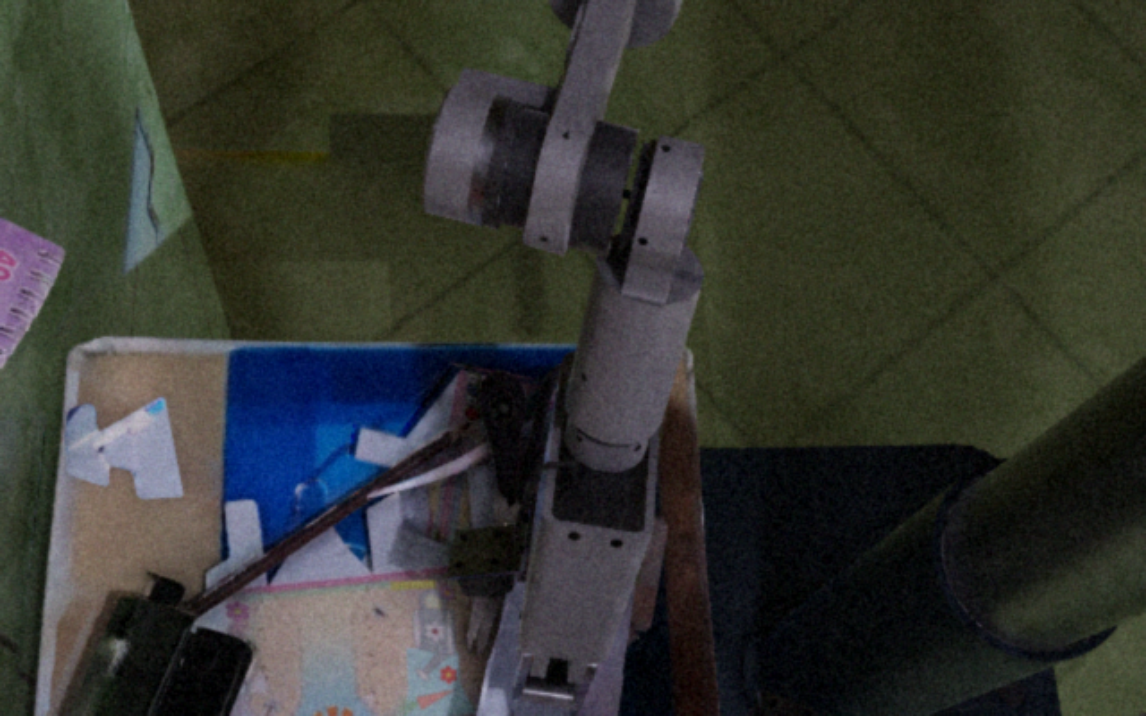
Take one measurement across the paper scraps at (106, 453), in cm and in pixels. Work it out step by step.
True span ≈ 5.6 cm
Endpoints: (66, 457), (173, 447)
Span in the image = sqrt((173 - 66)^2 + (457 - 447)^2) = 107 px
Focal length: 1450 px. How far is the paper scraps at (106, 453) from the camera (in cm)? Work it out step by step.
Depth = focal length * true span / span in the image = 1450 * 5.6 / 107 = 75.9 cm
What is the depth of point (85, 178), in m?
0.900
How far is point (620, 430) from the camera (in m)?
0.565
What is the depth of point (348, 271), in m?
1.973
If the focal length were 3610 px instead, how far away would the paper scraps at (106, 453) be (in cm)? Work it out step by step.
Depth = focal length * true span / span in the image = 3610 * 5.6 / 107 = 188.9 cm
